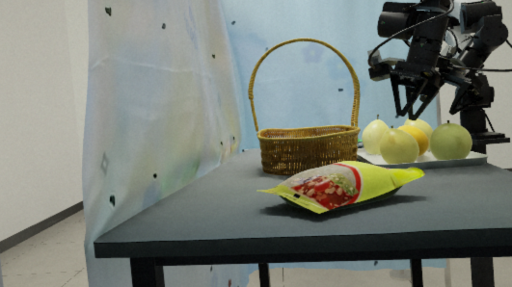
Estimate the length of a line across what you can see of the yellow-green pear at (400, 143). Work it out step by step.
Real size ≈ 7.1 cm
Opposite edges: (379, 145), (417, 142)
Size in the image = √((417 - 379)² + (145 - 142)²) = 38 px
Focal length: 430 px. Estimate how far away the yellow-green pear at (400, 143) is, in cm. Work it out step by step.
Depth = focal length × real size / size in the image = 430 × 7.1 / 38 = 80.3 cm
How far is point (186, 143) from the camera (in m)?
0.86
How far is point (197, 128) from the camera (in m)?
0.93
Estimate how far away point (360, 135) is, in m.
1.45
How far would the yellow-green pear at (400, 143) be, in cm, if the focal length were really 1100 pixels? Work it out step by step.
Depth = focal length × real size / size in the image = 1100 × 7.1 / 38 = 205.5 cm
